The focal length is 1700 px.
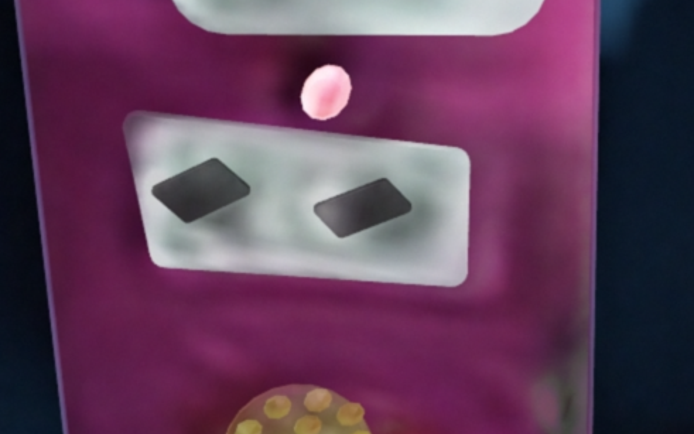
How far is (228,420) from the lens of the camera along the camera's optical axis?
169mm

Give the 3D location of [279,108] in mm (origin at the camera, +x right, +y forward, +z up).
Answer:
(-6, 158, 10)

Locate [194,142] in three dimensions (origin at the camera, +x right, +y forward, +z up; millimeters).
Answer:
(-14, 158, 7)

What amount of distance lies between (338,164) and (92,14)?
2.6 centimetres

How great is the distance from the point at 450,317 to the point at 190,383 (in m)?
0.027

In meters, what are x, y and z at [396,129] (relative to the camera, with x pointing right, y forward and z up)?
(0.005, 0.159, 0.008)

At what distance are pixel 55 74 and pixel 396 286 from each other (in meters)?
0.038

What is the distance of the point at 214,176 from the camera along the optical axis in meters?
0.158

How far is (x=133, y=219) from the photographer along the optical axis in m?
0.162

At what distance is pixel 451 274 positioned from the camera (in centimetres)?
16.3

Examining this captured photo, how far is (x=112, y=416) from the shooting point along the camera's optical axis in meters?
0.169

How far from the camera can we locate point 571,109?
158 mm

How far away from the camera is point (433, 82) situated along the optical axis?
15.7 centimetres

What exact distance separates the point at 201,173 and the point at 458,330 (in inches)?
1.18

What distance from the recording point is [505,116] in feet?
0.520

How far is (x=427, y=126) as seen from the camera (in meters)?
0.159
